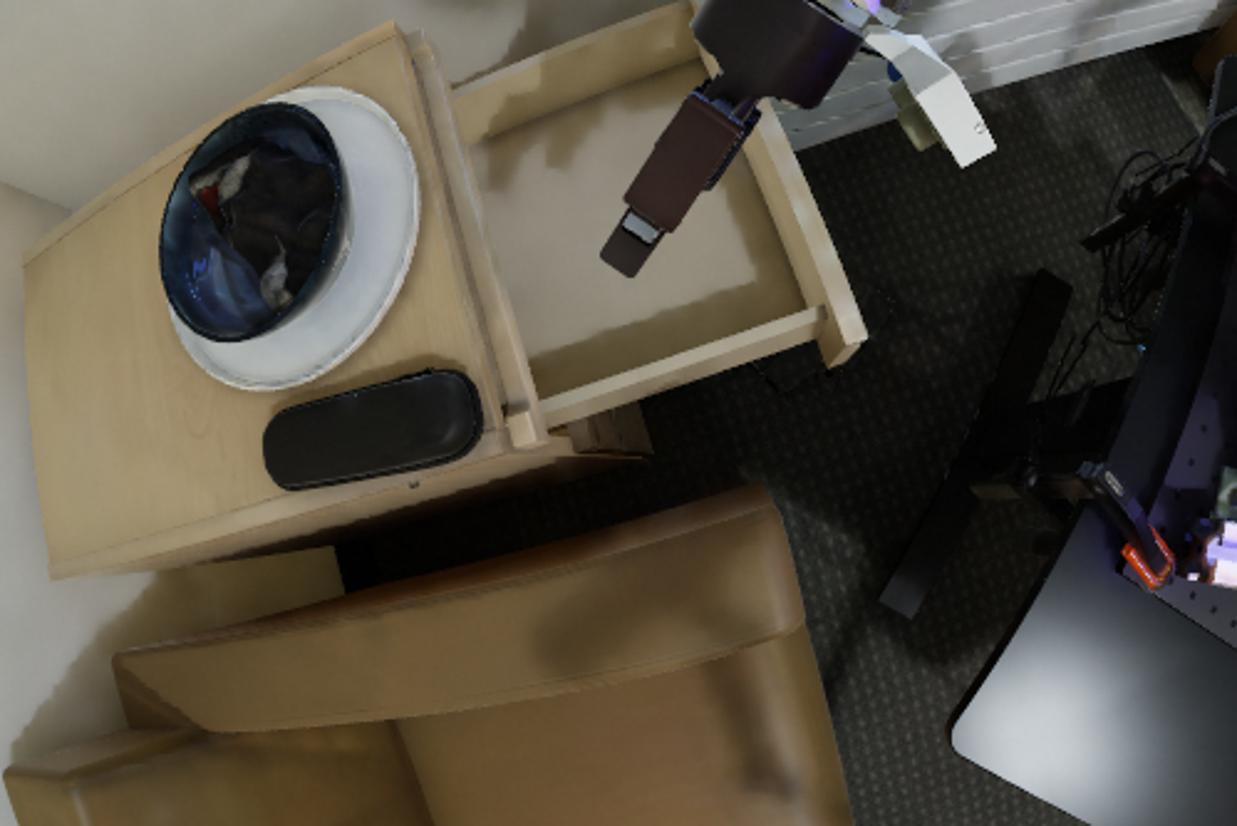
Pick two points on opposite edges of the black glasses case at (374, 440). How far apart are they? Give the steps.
Physical size ~ 6.4 cm
Edge pixels: (359, 387), (384, 475)
Size in pixels = sqrt((384 - 359)**2 + (475 - 387)**2) = 91 px
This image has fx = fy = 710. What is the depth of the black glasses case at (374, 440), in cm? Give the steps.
Distance from the camera = focal length * physical size / size in pixels = 710 * 6.4 / 91 = 49.9 cm
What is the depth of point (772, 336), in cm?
53.5
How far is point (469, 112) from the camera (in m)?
0.68
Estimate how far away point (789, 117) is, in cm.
90.2
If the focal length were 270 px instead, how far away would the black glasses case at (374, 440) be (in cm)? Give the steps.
Distance from the camera = focal length * physical size / size in pixels = 270 * 6.4 / 91 = 19.0 cm
